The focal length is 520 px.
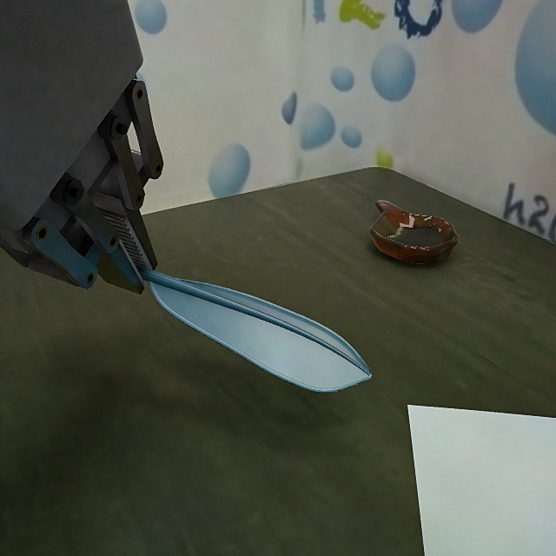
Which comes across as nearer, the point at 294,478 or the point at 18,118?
the point at 18,118

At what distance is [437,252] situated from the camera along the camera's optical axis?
438 millimetres

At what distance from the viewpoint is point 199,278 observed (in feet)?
1.394

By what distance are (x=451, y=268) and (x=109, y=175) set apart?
30.5 cm

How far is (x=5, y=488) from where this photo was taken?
0.836 feet

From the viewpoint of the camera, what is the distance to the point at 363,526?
242 mm

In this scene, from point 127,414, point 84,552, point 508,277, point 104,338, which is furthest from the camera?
point 508,277

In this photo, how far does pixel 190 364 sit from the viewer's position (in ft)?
1.099

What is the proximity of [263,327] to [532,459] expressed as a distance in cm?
15.7

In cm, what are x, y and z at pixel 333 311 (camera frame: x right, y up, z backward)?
(4.1, -2.5, -38.9)

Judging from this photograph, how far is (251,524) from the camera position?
0.791 feet

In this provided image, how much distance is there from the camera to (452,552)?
23.0 cm

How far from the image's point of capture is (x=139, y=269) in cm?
29.4

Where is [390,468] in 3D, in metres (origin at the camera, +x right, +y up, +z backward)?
(0.058, -0.099, -0.269)

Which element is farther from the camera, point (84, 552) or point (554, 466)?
point (554, 466)

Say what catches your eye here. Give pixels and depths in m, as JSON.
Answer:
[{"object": "glossy reddish-brown container", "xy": [409, 233], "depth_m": 0.474}, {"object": "blue feather quill pen", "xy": [260, 321], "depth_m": 0.282}]

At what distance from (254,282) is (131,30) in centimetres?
24.7

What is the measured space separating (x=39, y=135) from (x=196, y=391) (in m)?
0.188
